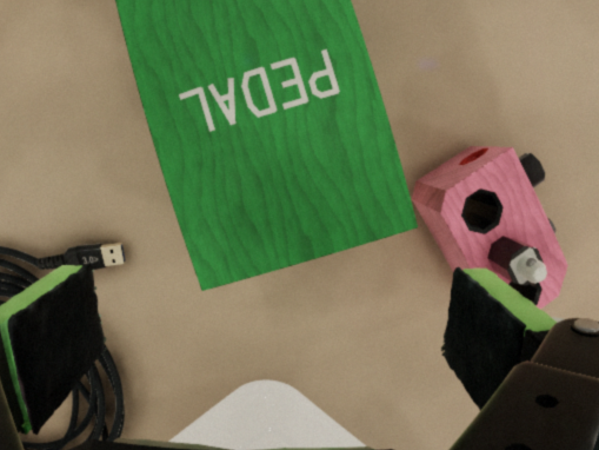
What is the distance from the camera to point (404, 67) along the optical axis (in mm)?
236

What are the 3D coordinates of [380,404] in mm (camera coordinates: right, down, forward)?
(49, 110, 269)

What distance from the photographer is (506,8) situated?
0.229 meters

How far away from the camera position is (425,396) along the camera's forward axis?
268mm

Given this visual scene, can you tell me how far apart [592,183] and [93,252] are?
295 mm

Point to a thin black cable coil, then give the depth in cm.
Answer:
(95, 252), 24.3 cm

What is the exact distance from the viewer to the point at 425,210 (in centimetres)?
22.6

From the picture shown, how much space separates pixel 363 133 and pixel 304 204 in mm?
29

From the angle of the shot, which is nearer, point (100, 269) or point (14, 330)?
point (14, 330)

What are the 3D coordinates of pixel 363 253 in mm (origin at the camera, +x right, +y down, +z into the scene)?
(35, 16, 253)

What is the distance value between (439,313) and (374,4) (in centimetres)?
17.7

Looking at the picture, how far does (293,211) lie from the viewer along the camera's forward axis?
14.5 centimetres

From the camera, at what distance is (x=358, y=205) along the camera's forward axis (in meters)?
0.145

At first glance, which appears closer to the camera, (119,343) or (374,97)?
(374,97)

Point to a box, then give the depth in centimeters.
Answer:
(233, 38), 13.6 centimeters

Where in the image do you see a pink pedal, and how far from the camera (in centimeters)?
[477,205], 22.0 centimeters

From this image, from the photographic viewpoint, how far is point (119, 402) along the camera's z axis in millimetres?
252

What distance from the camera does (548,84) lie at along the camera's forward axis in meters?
0.236

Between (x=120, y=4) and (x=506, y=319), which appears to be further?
(x=120, y=4)

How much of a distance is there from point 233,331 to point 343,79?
16.9cm
